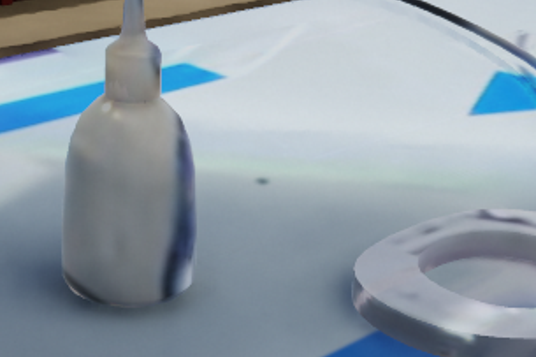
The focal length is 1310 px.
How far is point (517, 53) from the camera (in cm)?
65.5
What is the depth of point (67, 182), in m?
0.384
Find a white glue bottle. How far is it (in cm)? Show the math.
Location: (130, 206)
Opposite edges: (129, 98), (129, 307)
Apparent size = 307 − 98 = 209 px
Actual size ≈ 6.1 cm
Distance = focal length × actual size ÷ apparent size = 1310 × 6.1 ÷ 209 = 38.2 cm
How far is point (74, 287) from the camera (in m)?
0.394
